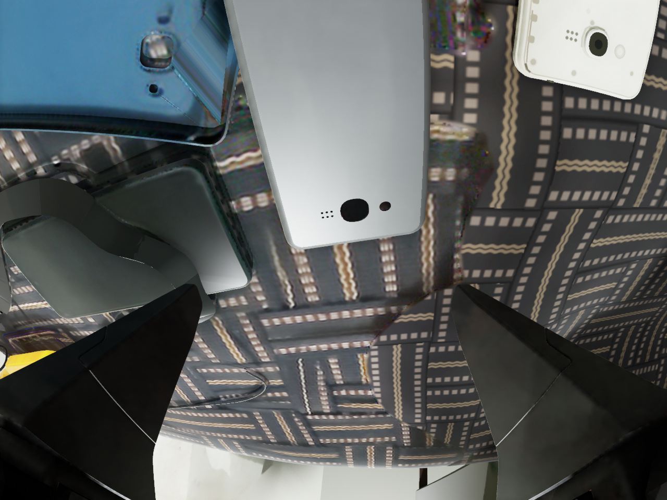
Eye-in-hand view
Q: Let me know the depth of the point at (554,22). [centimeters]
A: 8.4 centimeters
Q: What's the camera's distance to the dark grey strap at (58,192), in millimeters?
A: 128 millimeters
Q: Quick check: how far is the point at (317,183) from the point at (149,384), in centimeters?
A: 10.6 centimeters
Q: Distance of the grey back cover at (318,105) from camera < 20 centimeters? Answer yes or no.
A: yes
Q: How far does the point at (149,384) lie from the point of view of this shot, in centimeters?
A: 7.3 centimeters
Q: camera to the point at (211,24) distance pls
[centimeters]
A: 9.9 centimeters
